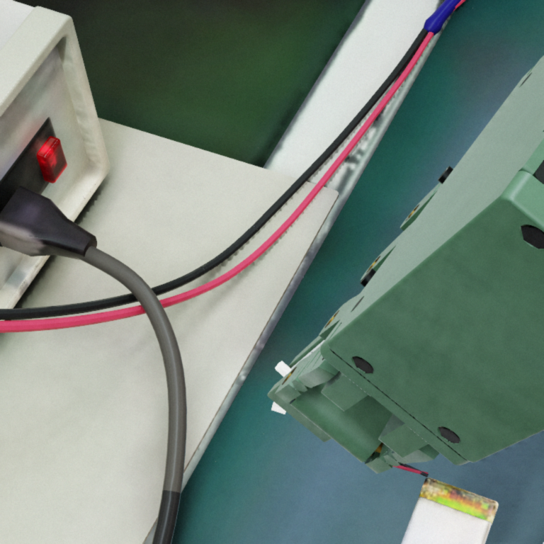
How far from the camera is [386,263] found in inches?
12.10

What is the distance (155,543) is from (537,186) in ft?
1.113

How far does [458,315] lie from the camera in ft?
0.839

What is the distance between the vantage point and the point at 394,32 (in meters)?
0.693

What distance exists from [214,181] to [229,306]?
0.224 ft

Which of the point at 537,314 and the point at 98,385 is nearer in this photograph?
the point at 537,314

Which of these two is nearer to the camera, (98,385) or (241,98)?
(98,385)

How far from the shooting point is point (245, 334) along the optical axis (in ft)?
1.959

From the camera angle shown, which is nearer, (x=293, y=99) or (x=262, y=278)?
(x=262, y=278)

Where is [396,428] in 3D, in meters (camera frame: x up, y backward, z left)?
(-0.034, -0.313, -0.027)

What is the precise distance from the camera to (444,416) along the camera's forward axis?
0.290 metres

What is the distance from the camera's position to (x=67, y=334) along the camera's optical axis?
0.603 metres

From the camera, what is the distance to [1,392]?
1.934 ft

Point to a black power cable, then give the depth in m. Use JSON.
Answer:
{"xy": [20, 215], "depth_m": 0.572}

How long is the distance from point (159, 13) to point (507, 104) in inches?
17.02

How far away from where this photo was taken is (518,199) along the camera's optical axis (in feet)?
0.722

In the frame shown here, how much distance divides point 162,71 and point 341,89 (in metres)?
0.095

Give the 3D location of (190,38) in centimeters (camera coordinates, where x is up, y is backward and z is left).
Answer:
(11.8, -72.0, 4.1)
